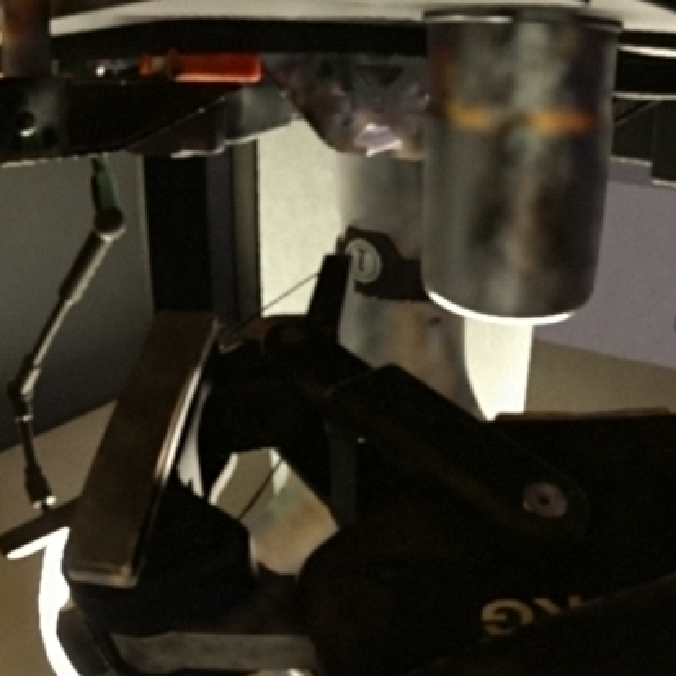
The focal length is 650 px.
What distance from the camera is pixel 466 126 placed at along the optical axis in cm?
15.3

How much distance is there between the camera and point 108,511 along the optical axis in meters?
0.074

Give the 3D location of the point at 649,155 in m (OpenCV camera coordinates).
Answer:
(0.406, -0.226, 0.748)

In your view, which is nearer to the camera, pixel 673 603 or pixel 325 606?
pixel 673 603

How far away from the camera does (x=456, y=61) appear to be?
0.491 feet

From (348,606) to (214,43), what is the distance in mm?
181

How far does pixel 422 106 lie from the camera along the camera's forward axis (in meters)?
0.260

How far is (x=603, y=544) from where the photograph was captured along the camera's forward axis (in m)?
0.075

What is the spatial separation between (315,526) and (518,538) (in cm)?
44.6

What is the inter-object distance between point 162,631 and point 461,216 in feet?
0.413

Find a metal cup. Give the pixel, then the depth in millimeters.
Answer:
(492, 82), 145 millimeters

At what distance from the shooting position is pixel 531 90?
0.469 ft

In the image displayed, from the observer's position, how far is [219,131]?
0.255 metres

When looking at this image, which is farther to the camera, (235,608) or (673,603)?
(235,608)

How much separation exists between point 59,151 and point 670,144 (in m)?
0.678

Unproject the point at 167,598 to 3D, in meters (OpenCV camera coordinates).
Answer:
(-0.020, 0.031, 0.070)

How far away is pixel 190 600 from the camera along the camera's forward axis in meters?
0.072
